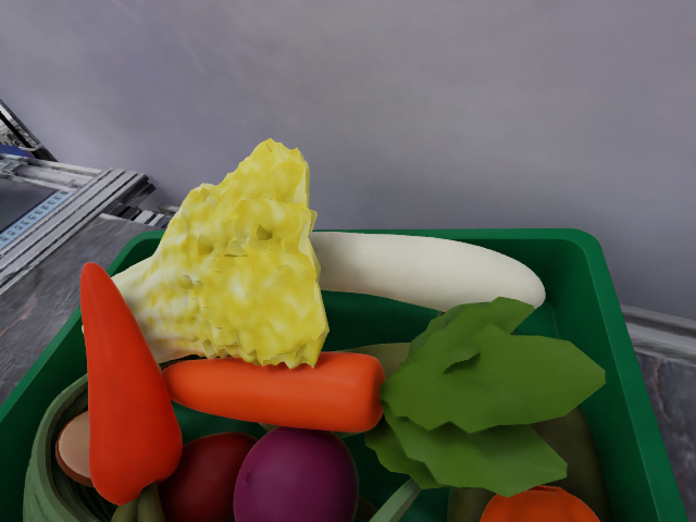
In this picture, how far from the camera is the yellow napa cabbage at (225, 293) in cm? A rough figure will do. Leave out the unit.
19
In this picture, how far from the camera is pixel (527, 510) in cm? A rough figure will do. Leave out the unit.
14
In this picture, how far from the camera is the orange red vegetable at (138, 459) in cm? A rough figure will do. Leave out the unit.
18
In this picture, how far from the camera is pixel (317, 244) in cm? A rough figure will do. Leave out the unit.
23
